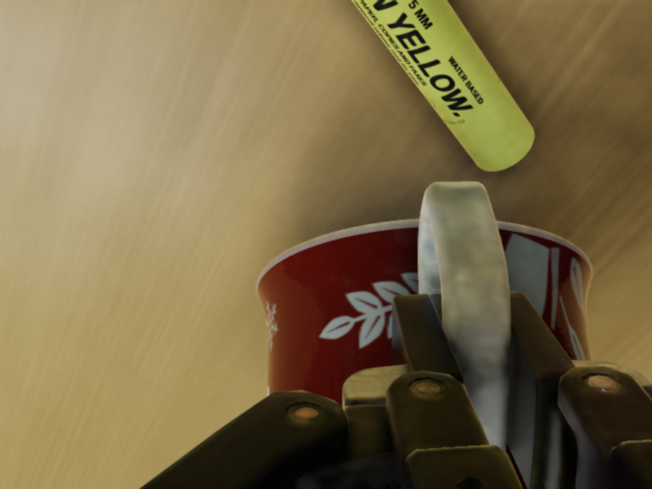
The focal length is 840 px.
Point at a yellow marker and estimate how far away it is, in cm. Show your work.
Location: (435, 32)
Edges: (421, 91), (478, 47)
Span in the image = sqrt((478 - 421)**2 + (91 - 47)**2) = 72 px
True span ~ 1.7 cm
Depth = focal length * true span / span in the image = 840 * 1.7 / 72 = 19.8 cm
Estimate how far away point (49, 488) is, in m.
0.357
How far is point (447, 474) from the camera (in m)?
0.095
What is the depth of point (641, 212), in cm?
25.5
